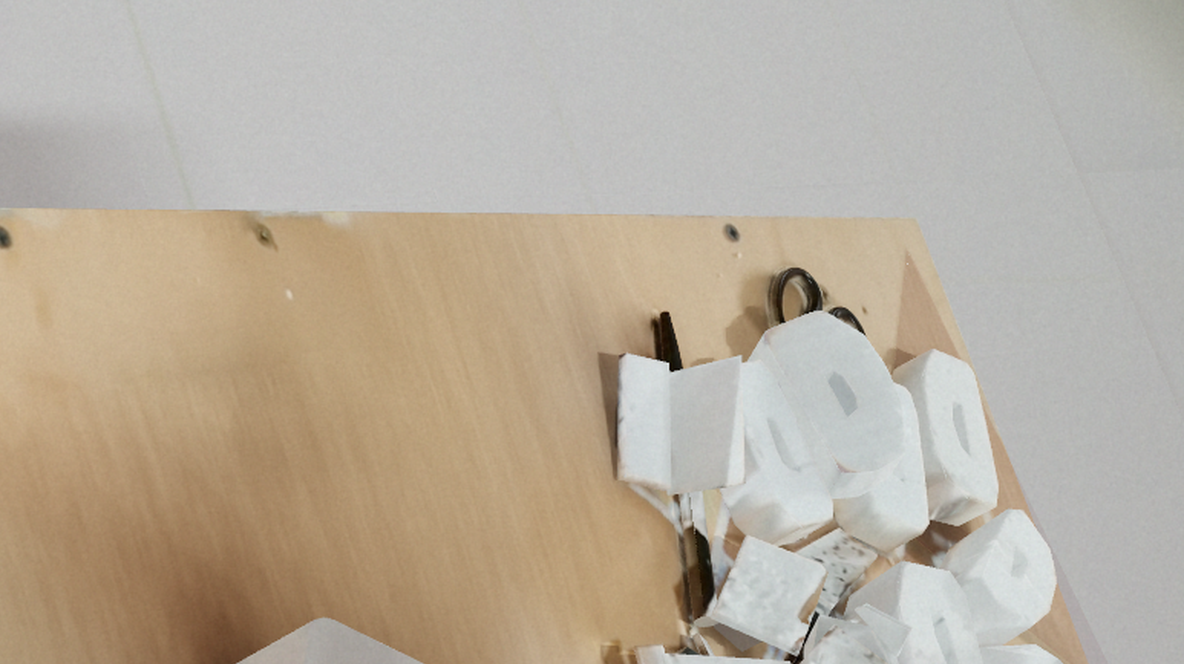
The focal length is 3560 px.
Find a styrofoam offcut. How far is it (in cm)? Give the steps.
Location: (657, 426)
Edges: (617, 424), (744, 424)
Span in the image = 744 − 617 = 127 px
Real span ≈ 4.8 cm
Distance = focal length × real span / span in the image = 3560 × 4.8 / 127 = 134.6 cm
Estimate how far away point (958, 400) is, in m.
1.510
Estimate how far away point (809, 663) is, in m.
1.327
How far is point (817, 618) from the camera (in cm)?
139.6
